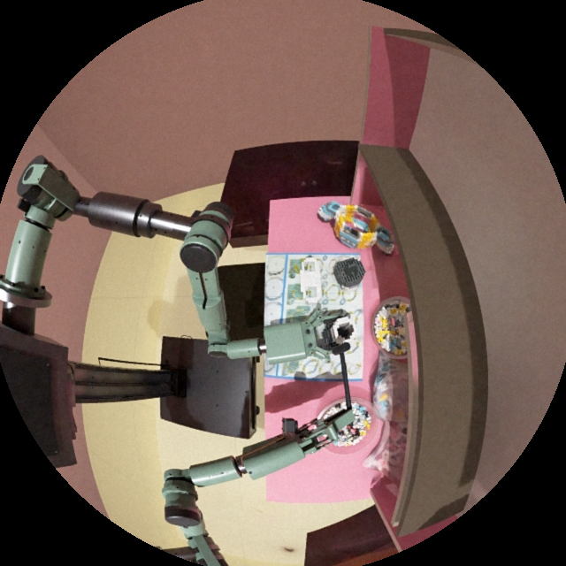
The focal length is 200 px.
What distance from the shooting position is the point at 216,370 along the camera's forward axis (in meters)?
0.95

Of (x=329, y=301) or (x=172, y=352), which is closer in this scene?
(x=329, y=301)

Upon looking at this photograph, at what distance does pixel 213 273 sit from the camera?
0.32 meters

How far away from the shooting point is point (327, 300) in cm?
57.7

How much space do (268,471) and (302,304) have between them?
0.44 m

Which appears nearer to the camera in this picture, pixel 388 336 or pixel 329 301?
pixel 388 336

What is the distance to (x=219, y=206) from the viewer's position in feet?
1.14

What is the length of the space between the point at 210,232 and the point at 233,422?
96.9 centimetres

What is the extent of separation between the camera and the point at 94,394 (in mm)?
419

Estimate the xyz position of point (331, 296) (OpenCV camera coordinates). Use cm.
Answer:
(14.1, 4.0, 57.9)

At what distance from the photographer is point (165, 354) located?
1016mm

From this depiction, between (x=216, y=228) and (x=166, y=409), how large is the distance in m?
1.17

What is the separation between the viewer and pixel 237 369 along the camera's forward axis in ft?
3.10

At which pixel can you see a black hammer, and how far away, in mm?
[337, 351], 377 mm

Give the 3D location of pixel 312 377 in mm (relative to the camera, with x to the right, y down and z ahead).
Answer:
(80, 255, 504)

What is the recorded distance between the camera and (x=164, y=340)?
105.1 cm

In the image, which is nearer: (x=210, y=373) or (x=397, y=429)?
(x=397, y=429)

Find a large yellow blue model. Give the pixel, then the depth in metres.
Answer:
(363, 242), 0.576 metres

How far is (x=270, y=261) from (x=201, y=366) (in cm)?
73.1
